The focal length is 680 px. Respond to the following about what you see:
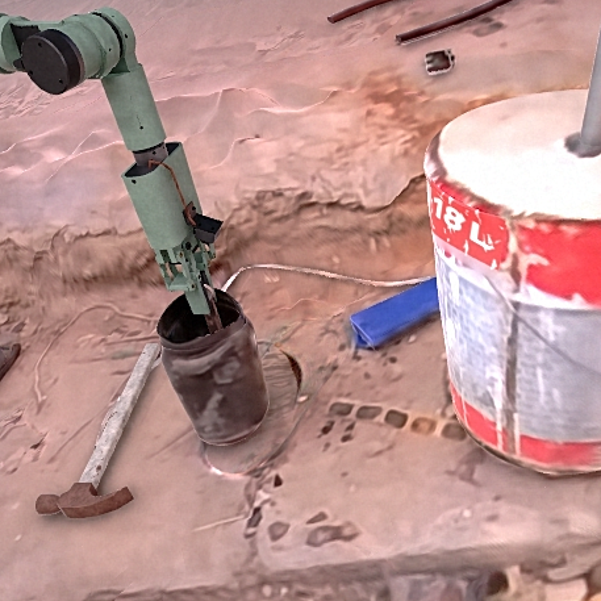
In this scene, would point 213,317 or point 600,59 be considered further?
point 213,317

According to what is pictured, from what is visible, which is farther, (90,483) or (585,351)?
(90,483)

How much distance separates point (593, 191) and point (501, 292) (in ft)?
0.40

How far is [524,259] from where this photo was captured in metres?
0.60

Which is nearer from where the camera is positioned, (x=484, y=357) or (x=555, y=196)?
(x=555, y=196)

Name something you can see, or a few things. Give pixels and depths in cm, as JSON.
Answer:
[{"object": "black jar", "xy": [230, 403], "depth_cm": 87.5}, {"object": "blue block", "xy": [387, 321], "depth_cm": 100.4}]

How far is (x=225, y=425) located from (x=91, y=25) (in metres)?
0.50

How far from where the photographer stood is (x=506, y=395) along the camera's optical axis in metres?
0.71

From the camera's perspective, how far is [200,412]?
88.1 centimetres

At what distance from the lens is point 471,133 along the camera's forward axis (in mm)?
712

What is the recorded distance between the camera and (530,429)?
721 mm

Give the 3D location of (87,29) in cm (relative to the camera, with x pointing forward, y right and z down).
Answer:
(65.0, -20.5, -26.0)

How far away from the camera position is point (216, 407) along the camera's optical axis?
873mm

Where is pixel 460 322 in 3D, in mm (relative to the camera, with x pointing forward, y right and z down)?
(711, 169, 23)

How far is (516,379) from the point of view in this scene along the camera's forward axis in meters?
0.69

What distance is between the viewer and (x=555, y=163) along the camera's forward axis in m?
0.63

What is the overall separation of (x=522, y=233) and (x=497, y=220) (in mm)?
24

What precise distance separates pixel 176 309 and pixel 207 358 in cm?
10.3
